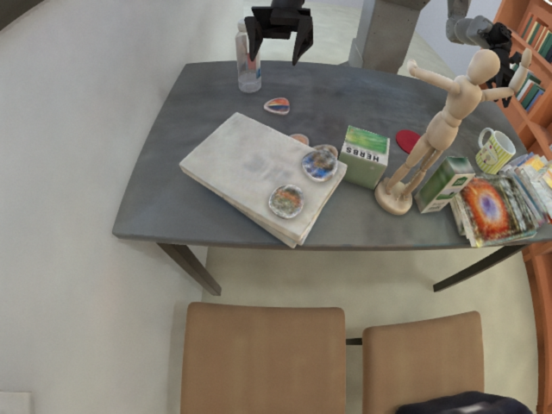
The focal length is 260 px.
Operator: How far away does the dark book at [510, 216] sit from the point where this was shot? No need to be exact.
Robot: I'd say 39 centimeters.
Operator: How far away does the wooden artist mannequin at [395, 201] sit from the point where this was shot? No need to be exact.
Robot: I'd say 44 centimeters.
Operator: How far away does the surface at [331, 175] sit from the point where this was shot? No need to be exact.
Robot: I'd say 38 centimeters.
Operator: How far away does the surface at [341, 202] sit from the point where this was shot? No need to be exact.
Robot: I'd say 46 centimeters.
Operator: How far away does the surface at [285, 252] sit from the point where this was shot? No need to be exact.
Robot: I'd say 119 centimeters.
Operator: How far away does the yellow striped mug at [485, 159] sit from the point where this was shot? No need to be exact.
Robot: I'd say 49 centimeters.
